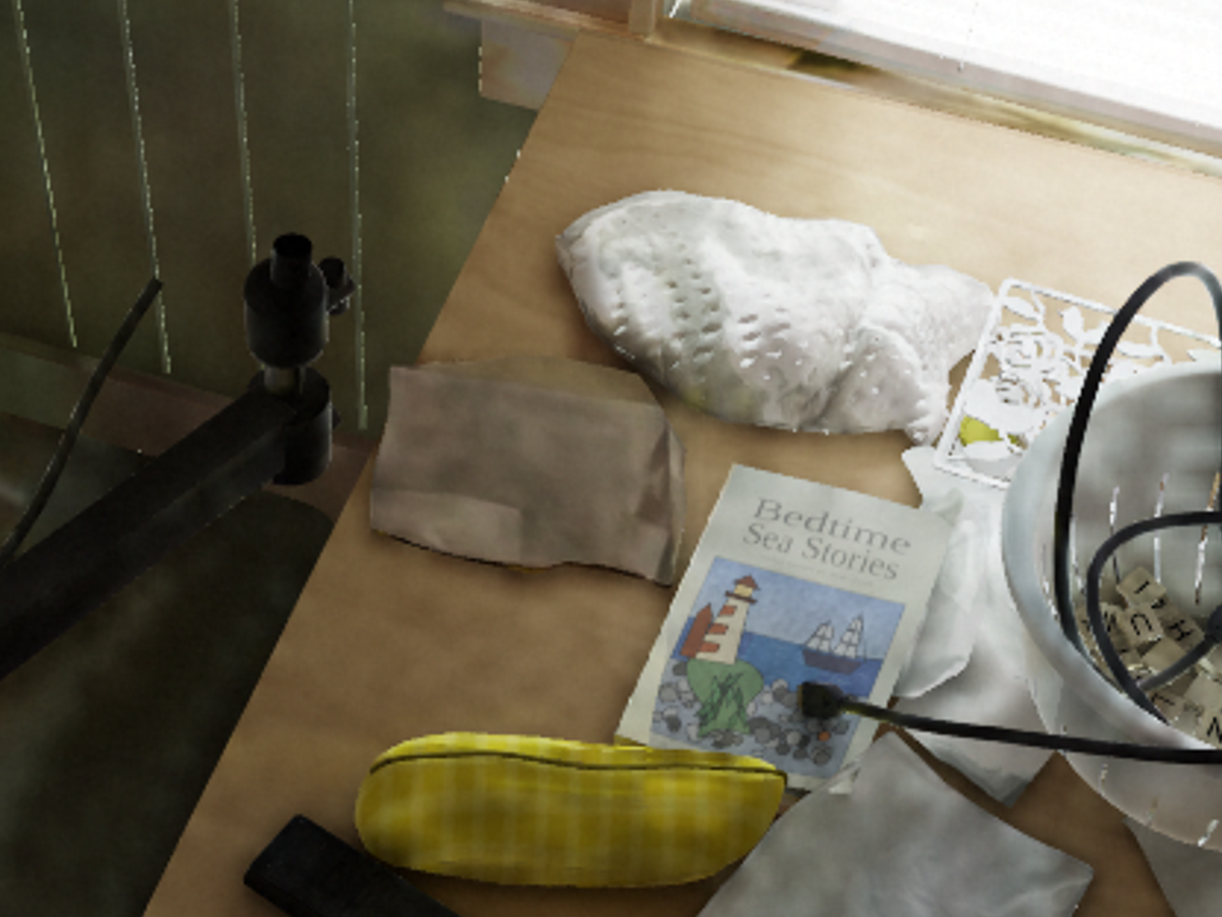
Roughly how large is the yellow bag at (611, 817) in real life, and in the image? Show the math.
Physical size ≈ 20.6 cm
Opposite edges: (358, 797), (766, 830)
Size in pixels = √((766 − 358)² + (830 − 797)²) = 409 px
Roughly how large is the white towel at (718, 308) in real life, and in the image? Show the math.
Physical size ≈ 23.7 cm
Opposite edges: (570, 283), (965, 352)
Size in pixels = √((965 − 570)² + (352 − 283)²) = 401 px
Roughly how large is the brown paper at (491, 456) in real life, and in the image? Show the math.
Physical size ≈ 17.7 cm
Opposite edges: (382, 438), (683, 488)
Size in pixels = √((683 − 382)² + (488 − 438)²) = 305 px
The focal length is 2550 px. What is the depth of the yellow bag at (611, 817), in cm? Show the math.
Distance = focal length × physical size ÷ size in pixels = 2550 × 20.6 ÷ 409 = 128.4 cm
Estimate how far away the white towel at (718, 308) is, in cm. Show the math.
Distance = focal length × physical size ÷ size in pixels = 2550 × 23.7 ÷ 401 = 150.7 cm
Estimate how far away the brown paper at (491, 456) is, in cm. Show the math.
Distance = focal length × physical size ÷ size in pixels = 2550 × 17.7 ÷ 305 = 148.0 cm
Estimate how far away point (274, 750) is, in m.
1.37
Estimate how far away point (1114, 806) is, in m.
1.33
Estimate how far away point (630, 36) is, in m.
1.75
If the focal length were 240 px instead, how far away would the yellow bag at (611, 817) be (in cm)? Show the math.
Distance = focal length × physical size ÷ size in pixels = 240 × 20.6 ÷ 409 = 12.1 cm
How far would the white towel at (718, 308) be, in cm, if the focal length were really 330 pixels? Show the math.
Distance = focal length × physical size ÷ size in pixels = 330 × 23.7 ÷ 401 = 19.5 cm
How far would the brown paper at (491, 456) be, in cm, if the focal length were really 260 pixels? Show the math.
Distance = focal length × physical size ÷ size in pixels = 260 × 17.7 ÷ 305 = 15.1 cm
